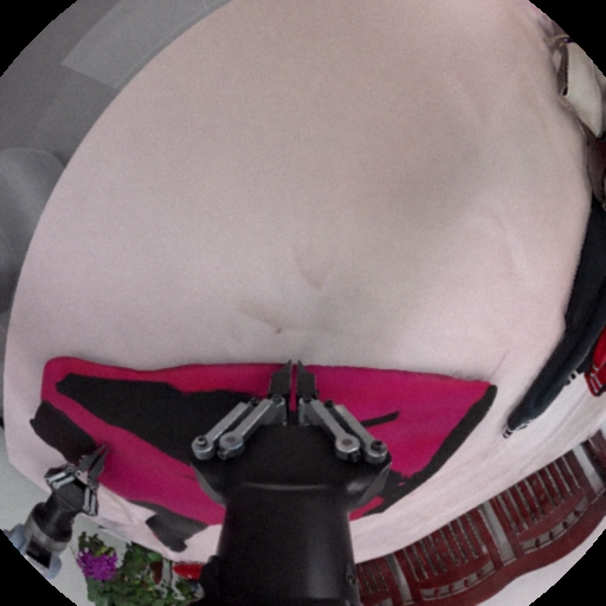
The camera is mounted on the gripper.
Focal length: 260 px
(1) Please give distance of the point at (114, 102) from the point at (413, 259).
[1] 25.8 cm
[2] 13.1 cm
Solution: [1] 25.8 cm
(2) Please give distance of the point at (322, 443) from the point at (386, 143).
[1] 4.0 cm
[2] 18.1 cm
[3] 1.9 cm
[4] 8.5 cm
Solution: [2] 18.1 cm
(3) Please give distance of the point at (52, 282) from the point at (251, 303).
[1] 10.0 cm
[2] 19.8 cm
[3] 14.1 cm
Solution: [2] 19.8 cm
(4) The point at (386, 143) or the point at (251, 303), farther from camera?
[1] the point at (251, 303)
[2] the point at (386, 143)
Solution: [1] the point at (251, 303)
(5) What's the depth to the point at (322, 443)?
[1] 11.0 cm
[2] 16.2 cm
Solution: [1] 11.0 cm
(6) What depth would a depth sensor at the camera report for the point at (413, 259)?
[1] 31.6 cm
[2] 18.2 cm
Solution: [2] 18.2 cm
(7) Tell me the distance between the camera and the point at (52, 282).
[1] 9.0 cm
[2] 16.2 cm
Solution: [2] 16.2 cm
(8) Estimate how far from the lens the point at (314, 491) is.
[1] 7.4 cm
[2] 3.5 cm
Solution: [1] 7.4 cm
